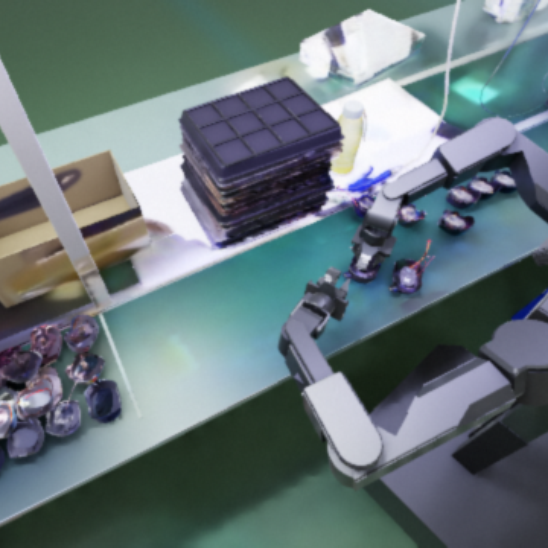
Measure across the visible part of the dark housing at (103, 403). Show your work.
True span ≈ 10.0 cm
Edge pixels: (99, 380), (108, 422)
Apparent span = √((108 - 99)² + (422 - 380)²) = 43 px
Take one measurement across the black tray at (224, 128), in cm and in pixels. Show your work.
True span ≈ 36.0 cm
Edge pixels: (196, 147), (321, 105)
Apparent span = √((321 - 196)² + (147 - 105)²) = 132 px
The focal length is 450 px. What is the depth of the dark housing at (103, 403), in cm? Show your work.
Depth = focal length × true span / apparent span = 450 × 10.0 / 43 = 104.7 cm
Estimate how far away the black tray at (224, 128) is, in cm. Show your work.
Depth = focal length × true span / apparent span = 450 × 36.0 / 132 = 122.7 cm
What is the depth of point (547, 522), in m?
1.353
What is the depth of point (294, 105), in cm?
122.8
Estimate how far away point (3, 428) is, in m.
1.019
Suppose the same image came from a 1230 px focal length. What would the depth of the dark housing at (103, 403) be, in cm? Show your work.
Depth = focal length × true span / apparent span = 1230 × 10.0 / 43 = 286.0 cm
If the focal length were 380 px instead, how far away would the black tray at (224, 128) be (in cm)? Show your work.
Depth = focal length × true span / apparent span = 380 × 36.0 / 132 = 103.6 cm
